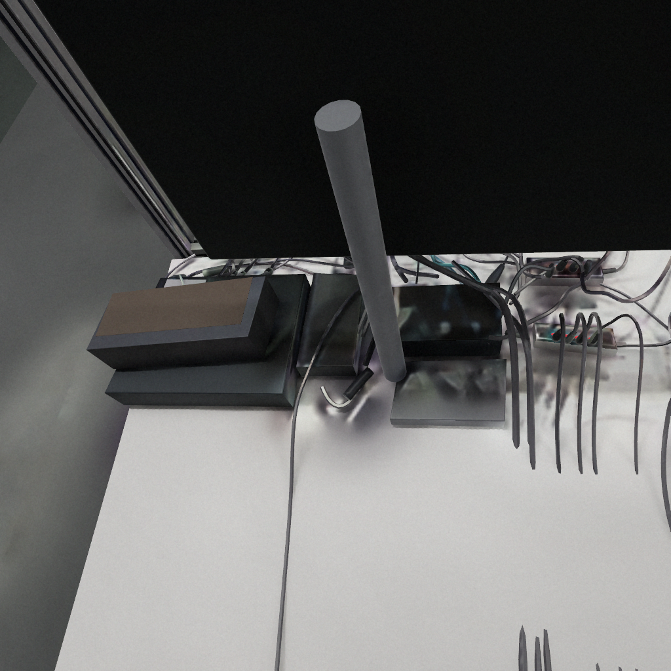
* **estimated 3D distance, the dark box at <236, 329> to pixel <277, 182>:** 25.6cm
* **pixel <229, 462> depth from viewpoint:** 66.2cm
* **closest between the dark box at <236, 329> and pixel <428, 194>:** pixel <428, 194>
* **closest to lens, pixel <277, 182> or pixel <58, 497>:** pixel <277, 182>
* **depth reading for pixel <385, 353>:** 57.1cm
